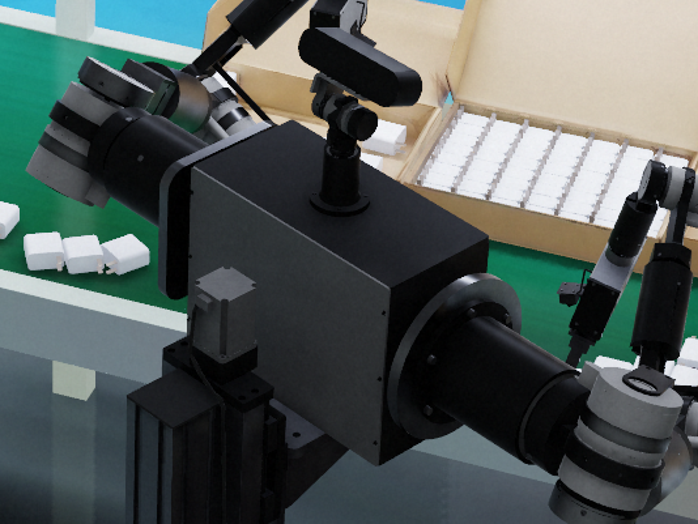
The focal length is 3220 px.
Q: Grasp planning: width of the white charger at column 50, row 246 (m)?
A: 0.05 m
